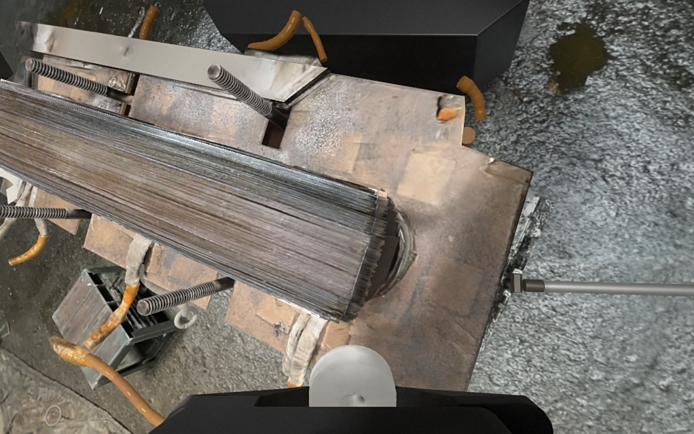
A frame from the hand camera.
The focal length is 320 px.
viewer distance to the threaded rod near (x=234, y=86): 8.8 in.
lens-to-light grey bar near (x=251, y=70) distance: 11.4 in.
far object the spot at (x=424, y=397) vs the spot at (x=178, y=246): The spot at (x=178, y=246).
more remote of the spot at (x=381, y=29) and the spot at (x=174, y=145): The spot at (x=381, y=29).
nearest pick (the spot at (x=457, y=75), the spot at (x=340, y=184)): The spot at (x=340, y=184).
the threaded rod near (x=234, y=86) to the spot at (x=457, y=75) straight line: 20.0 in.
